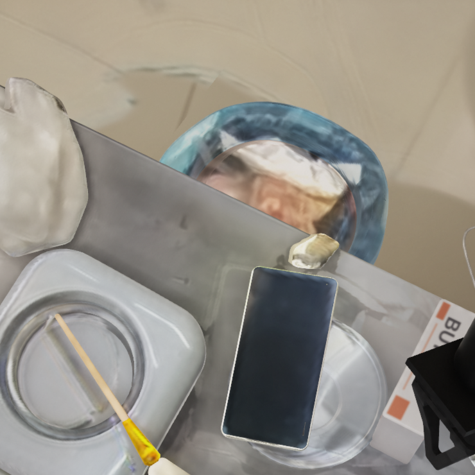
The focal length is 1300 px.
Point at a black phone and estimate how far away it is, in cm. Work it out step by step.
Pixel: (270, 386)
Opposite edges: (263, 444), (295, 272)
Span in pixels = √((295 − 263)² + (444 − 272)²) = 175 px
Physical span ≈ 16.3 cm
Distance = focal length × physical span ÷ span in pixels = 1300 × 16.3 ÷ 175 = 121.1 cm
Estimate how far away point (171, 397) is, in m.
1.191
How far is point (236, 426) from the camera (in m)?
1.166
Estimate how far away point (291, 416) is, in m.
1.159
